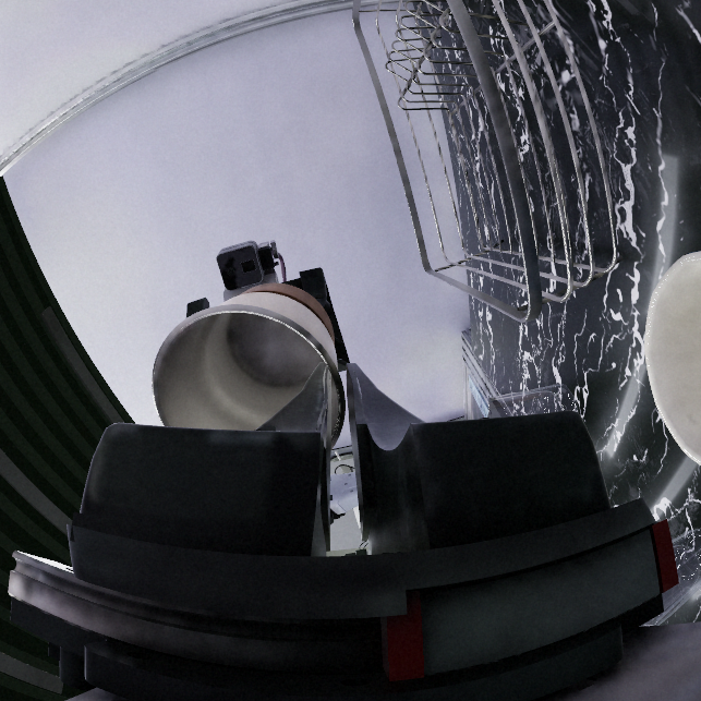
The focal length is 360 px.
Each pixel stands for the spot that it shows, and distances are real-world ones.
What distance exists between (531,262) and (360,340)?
622mm

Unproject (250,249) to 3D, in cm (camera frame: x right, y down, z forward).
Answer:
(-9.8, -9.9, 33.0)

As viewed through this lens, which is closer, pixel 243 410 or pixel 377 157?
pixel 243 410

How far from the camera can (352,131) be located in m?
0.556

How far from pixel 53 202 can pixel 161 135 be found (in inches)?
11.91

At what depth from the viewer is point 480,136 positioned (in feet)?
1.309

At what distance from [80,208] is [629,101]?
0.873 metres

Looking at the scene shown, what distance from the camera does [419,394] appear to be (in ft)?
3.005

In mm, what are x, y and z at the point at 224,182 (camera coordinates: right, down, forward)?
(-234, -312, 583)

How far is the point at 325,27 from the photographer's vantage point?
0.438 metres

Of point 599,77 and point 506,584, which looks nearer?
point 506,584

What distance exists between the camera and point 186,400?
0.153 m

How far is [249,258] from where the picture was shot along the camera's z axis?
1.099ft

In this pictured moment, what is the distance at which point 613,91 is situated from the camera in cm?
15.7

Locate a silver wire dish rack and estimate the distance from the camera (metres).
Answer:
[531,275], 0.194 metres

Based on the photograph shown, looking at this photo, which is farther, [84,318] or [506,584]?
[84,318]

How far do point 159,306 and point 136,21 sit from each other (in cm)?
57.8

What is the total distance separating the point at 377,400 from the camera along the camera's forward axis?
0.319ft
